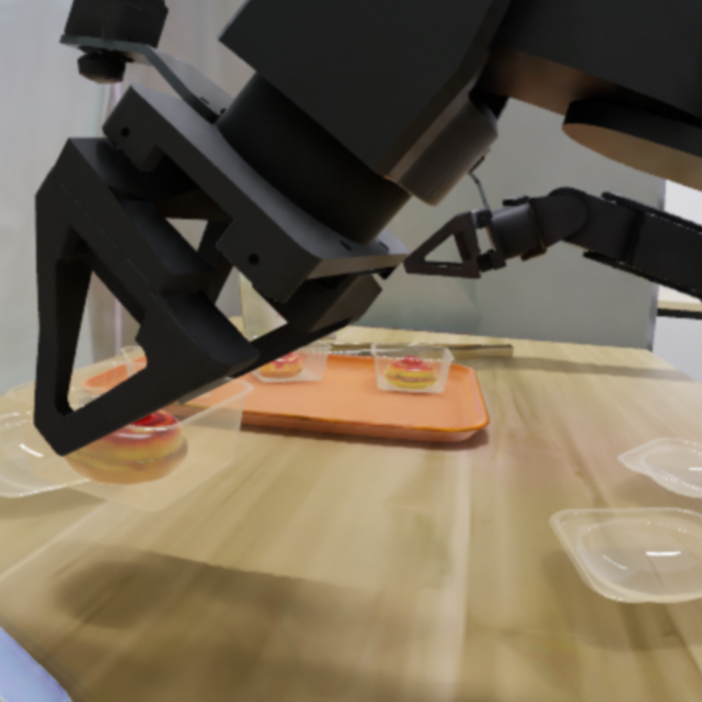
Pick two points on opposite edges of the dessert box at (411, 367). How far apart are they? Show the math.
Actual size ≈ 5.9 cm
Edges: (375, 365), (448, 370)
Size in pixels = √((448 - 375)² + (370 - 365)²) = 73 px
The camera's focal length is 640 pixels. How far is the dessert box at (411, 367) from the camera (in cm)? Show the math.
Distance = focal length × actual size / size in pixels = 640 × 5.9 / 73 = 51.7 cm
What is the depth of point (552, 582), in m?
0.23
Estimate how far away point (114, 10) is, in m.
0.18
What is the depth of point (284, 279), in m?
0.13
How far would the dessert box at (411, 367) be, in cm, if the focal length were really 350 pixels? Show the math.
Distance = focal length × actual size / size in pixels = 350 × 5.9 / 73 = 28.3 cm
